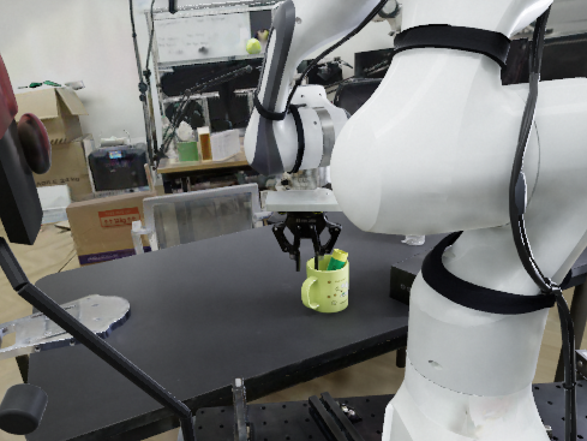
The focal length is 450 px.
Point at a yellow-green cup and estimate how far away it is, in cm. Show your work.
Pixel: (327, 297)
Edges: (302, 283), (348, 283)
Size in the image = 348 - 302 = 46 px
Actual size ≈ 9.7 cm
Distance from the camera = focal length · actual size / size in the image = 450 · 9.7 / 46 = 94.9 cm
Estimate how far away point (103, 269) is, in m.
1.247
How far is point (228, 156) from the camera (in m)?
2.320
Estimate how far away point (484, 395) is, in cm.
38.6
